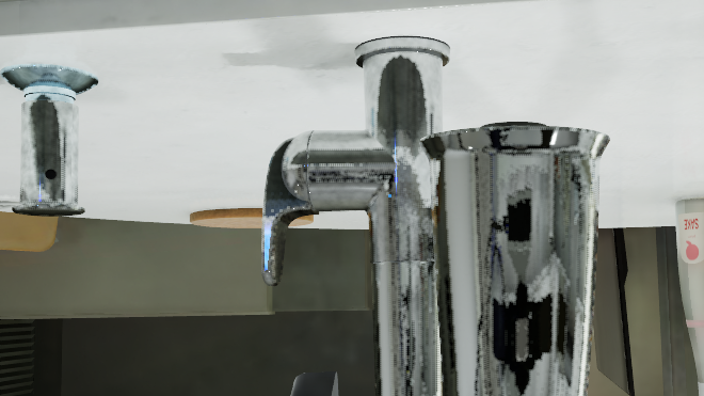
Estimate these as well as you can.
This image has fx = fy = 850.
The left-right offset of the faucet handle with respect to the end effector is 9 cm to the left.
Lining up the fingers on the surface at [611, 86] means moving them 10 cm to the right and 2 cm up.
Relative to the end effector, the surface at [104, 17] falls on the left.
The gripper's remaining advance to be level with the faucet handle is 28 cm.
As shown by the wrist cam, the gripper reaches the surface at [104, 17] in aim by moving up.
The surface at [611, 86] lies ahead of the gripper tips, along the gripper axis, by 39 cm.
